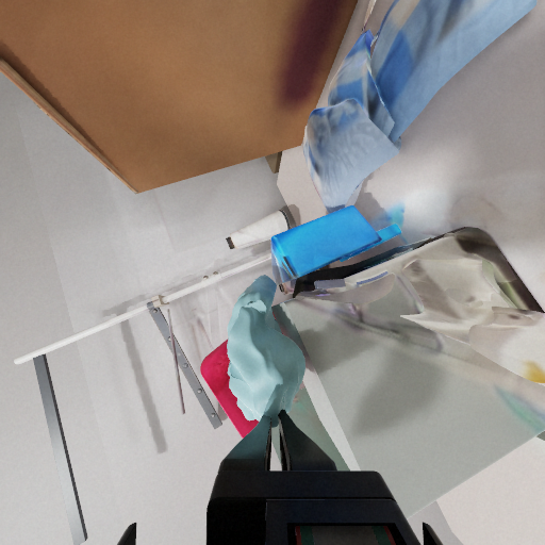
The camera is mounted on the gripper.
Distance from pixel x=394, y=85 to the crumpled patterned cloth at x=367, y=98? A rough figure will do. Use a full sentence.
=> The direct distance between the crumpled patterned cloth at x=367, y=98 and pixel x=394, y=85 works out to 2 cm.
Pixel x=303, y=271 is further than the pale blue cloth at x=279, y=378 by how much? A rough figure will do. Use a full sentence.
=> Compared with the pale blue cloth at x=279, y=378, pixel x=303, y=271 is farther from the lens by 7 cm.
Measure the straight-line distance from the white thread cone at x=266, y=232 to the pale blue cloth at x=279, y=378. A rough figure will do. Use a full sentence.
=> The white thread cone at x=266, y=232 and the pale blue cloth at x=279, y=378 are 40 cm apart.
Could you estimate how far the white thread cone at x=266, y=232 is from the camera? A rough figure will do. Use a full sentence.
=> The z-distance from the camera to the white thread cone at x=266, y=232 is 49 cm.
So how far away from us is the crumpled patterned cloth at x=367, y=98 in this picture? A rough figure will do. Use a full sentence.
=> The image puts the crumpled patterned cloth at x=367, y=98 at a depth of 17 cm.
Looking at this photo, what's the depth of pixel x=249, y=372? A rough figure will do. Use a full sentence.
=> Pixel x=249, y=372 sits 16 cm from the camera.
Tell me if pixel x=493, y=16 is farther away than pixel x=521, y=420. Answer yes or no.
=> No
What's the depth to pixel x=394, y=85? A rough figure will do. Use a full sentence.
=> The camera is separated from pixel x=394, y=85 by 15 cm.
